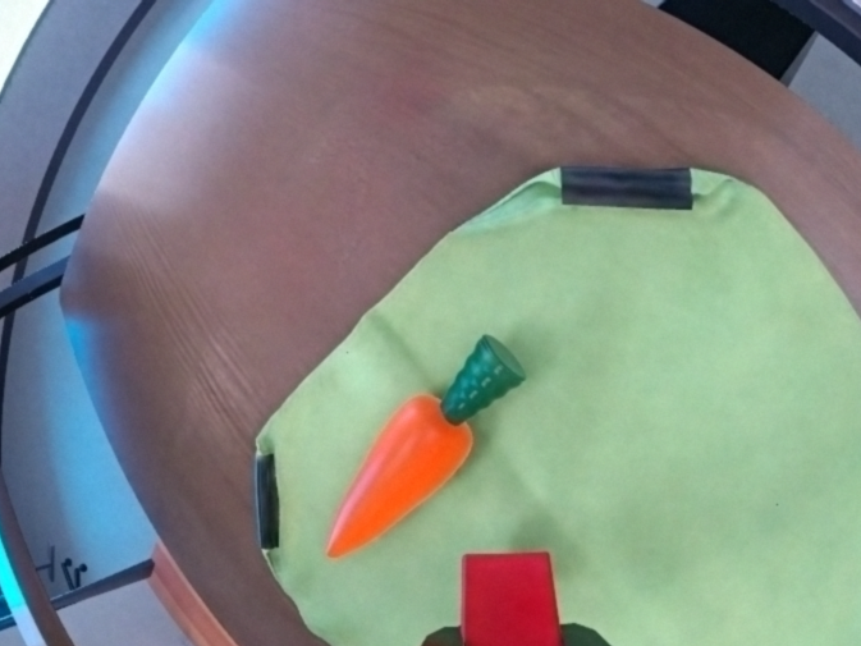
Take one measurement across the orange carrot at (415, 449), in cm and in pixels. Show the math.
Physical size: about 3.0 cm
Endpoints: (387, 422), (446, 480)
Size in the image = sqrt((446 - 387)^2 + (480 - 422)^2) = 83 px
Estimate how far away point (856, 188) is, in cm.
11.4
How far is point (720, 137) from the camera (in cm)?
13.2
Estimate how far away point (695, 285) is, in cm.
13.7
